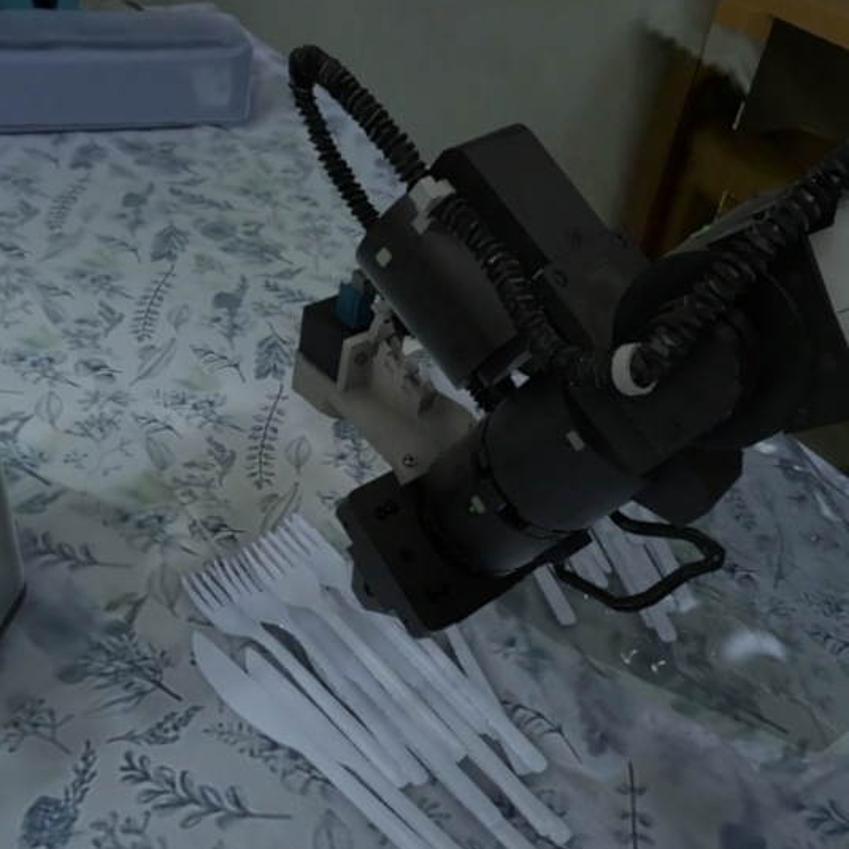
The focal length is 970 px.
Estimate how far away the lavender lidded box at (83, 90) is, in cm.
84.9
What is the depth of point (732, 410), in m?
0.249
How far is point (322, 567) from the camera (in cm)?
52.0
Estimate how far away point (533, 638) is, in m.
0.521
